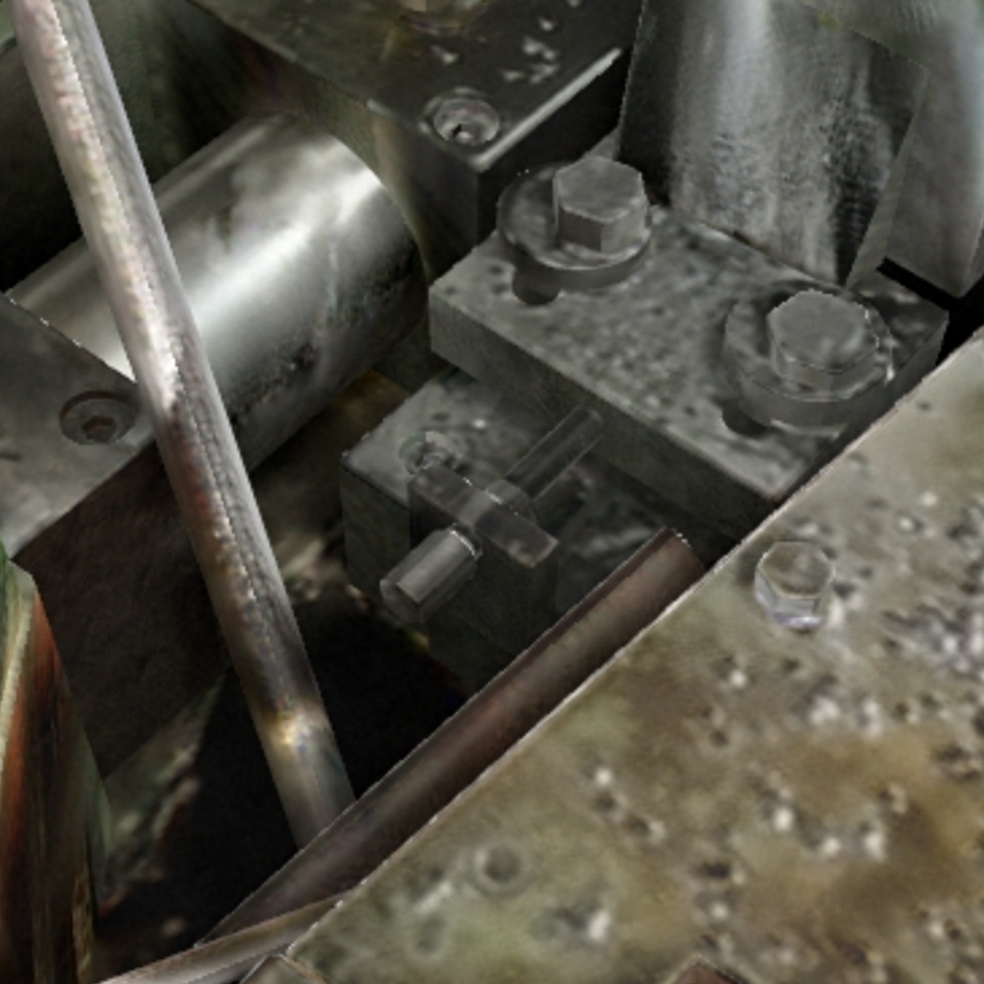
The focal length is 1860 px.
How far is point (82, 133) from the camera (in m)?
0.395
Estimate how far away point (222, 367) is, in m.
0.478
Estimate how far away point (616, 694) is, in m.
0.396
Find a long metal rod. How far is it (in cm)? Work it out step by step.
Pixel: (230, 572)
Edge pixels: (148, 416), (218, 393)
Size in the image = √((218 - 148)² + (416 - 393)²) = 74 px
Physical size ≈ 1.6 cm
Depth = focal length · physical size / size in the image = 1860 · 1.6 / 74 = 40.2 cm
